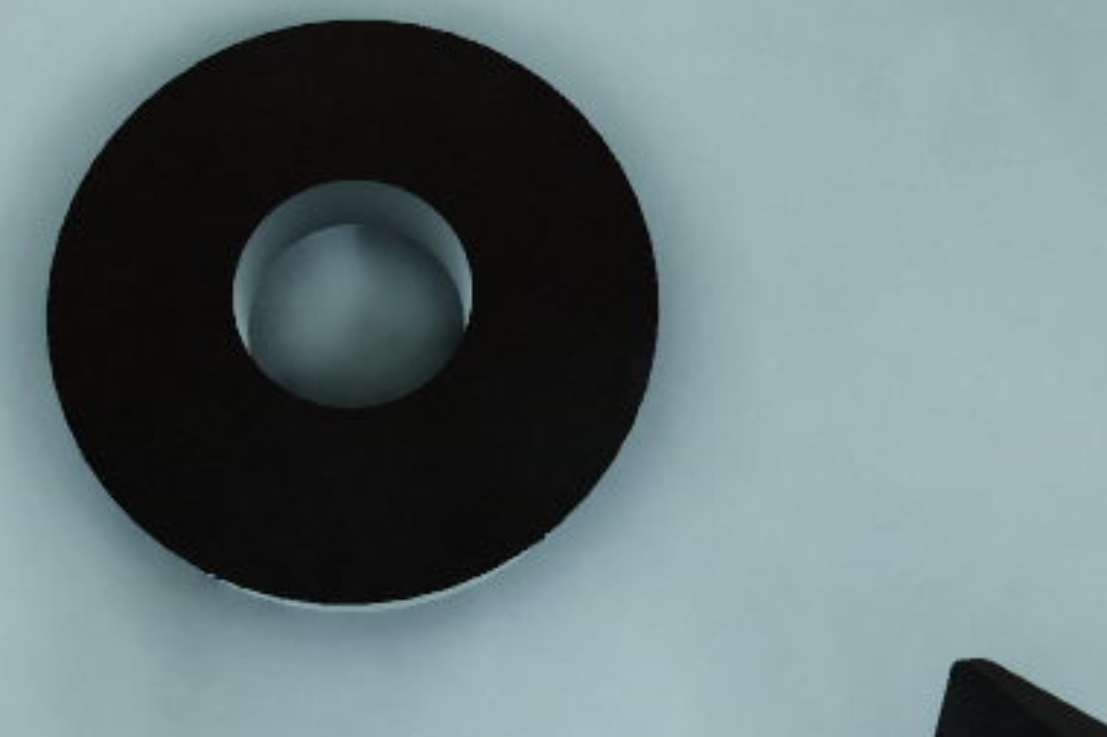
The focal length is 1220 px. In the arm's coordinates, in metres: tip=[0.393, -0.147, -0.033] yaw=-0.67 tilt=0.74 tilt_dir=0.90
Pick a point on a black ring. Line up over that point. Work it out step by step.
Black ring: pixel (482, 429)
Spot straight below the gripper: (389, 704)
Error right in the image ≈ 0.012 m
Error up in the image ≈ 0.034 m
Image right, in the arm's axes = (cos(yaw), sin(yaw)) = (cos(-0.67), sin(-0.67)) = (0.784, -0.621)
Image up, in the arm's axes = (-sin(yaw), cos(yaw)) = (0.621, 0.784)
Move = error right · image right + error up · image up = 0.012 · (0.784, -0.621) + 0.034 · (0.621, 0.784) = (0.031, 0.019) m
Target = tip + move = (0.393, -0.147) + (0.031, 0.019) = (0.424, -0.128) m
Distance to move = √(0.031² + 0.019²) = 0.036 m
Lined up to begin with (within 0.02 m)? 0.036 ≥ 0.02, so no
